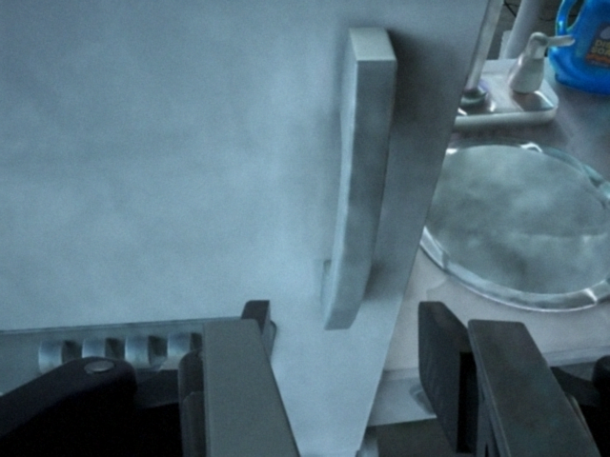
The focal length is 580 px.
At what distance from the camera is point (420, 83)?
167 mm

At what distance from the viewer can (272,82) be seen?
16.2 centimetres

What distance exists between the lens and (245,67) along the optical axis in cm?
15.7

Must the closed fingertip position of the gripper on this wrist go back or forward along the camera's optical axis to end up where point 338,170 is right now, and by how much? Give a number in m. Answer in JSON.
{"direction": "forward", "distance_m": 0.040}

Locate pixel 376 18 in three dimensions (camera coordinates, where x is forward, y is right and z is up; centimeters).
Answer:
(15.0, 1.8, 5.5)

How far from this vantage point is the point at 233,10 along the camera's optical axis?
0.145 m

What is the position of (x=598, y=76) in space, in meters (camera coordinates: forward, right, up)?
(0.495, 0.251, 0.130)

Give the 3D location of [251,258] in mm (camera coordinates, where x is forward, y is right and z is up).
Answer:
(221, -21, -11)

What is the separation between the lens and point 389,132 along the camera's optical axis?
15.0cm

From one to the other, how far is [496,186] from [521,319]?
0.156 metres

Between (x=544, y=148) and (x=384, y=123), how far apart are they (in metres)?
0.354

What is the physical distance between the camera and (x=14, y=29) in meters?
0.143

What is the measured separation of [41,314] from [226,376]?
186 mm

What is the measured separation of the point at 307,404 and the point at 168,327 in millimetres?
111

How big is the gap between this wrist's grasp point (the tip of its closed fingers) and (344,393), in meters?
0.180

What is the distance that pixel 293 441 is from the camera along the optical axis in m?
0.061

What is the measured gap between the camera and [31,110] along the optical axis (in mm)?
161

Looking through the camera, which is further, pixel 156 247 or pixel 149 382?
pixel 156 247

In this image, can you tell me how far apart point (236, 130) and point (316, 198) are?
0.040 m

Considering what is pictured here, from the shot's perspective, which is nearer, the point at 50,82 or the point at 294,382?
the point at 50,82

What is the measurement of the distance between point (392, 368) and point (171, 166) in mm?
200

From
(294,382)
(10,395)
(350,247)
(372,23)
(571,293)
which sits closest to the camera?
(10,395)

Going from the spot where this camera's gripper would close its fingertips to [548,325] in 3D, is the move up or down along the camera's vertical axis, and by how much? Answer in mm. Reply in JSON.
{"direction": "down", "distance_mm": 30}

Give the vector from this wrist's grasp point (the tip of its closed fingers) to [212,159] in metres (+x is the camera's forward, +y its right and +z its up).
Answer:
(0.031, -0.039, 0.050)

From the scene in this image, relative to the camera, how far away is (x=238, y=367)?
3.16 inches

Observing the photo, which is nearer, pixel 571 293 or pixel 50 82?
pixel 50 82

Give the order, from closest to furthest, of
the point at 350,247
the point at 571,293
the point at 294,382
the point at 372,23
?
the point at 372,23
the point at 350,247
the point at 294,382
the point at 571,293
